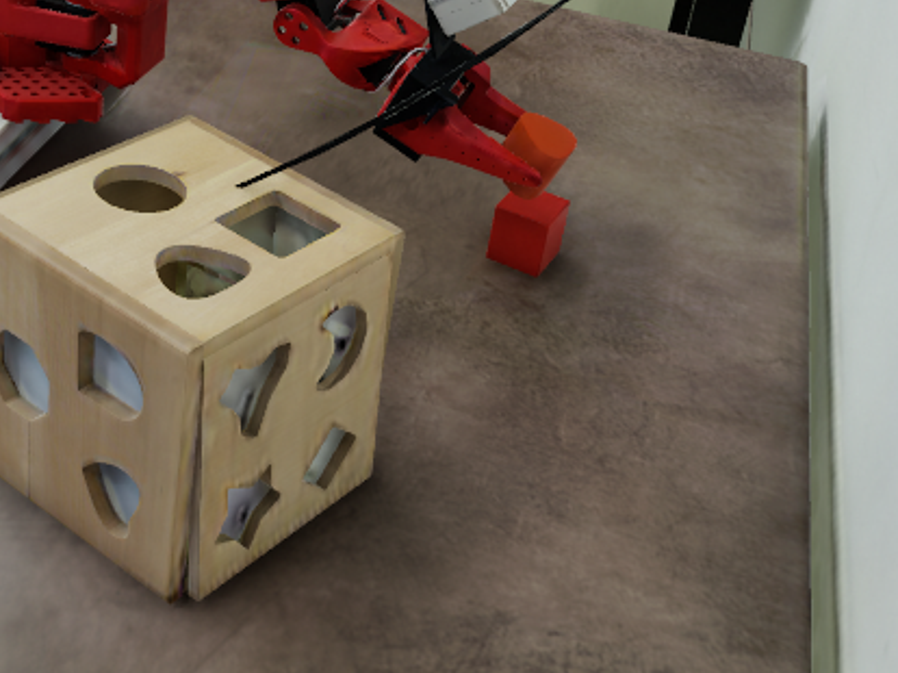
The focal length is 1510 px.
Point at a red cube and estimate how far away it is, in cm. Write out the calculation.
Position in the image: (523, 222)
Edge pixels: (492, 223), (561, 239)
Apparent size = sqrt((561 - 492)**2 + (239 - 223)**2) = 71 px
Actual size ~ 4.6 cm
Distance = focal length * actual size / apparent size = 1510 * 4.6 / 71 = 97.8 cm
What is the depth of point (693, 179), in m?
1.067
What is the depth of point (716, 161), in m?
1.094
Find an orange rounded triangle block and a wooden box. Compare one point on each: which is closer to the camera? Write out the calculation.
Orange rounded triangle block: at (545, 148), depth ~ 86.0 cm
Wooden box: at (77, 305), depth ~ 62.1 cm
Comparison: 62.1 < 86.0
Answer: wooden box
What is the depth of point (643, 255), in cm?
97.0
